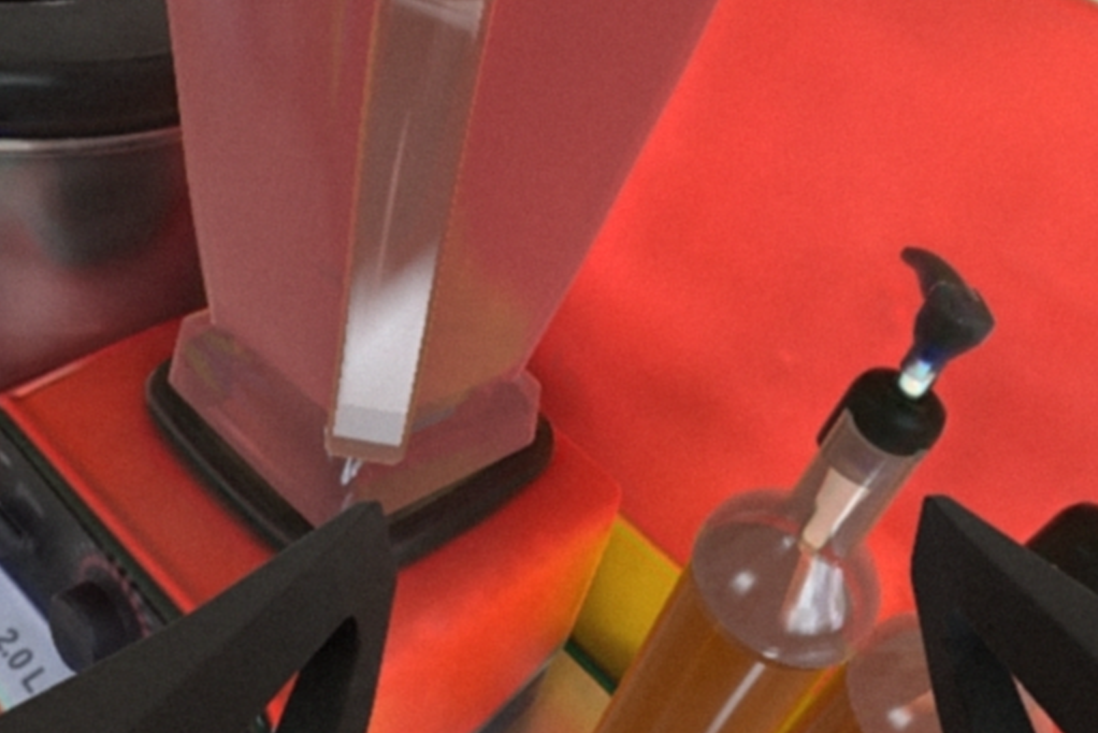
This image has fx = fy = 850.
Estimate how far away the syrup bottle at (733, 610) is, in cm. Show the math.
Physical span ≈ 6.3 cm
Opposite edges: (682, 571), (822, 679)
Span in pixels = sqrt((822 - 682)^2 + (679 - 571)^2) = 177 px
Depth = focal length * physical span / span in pixels = 850 * 6.3 / 177 = 30.3 cm
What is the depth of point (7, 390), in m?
0.308
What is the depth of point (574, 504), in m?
0.354
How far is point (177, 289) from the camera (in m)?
0.374
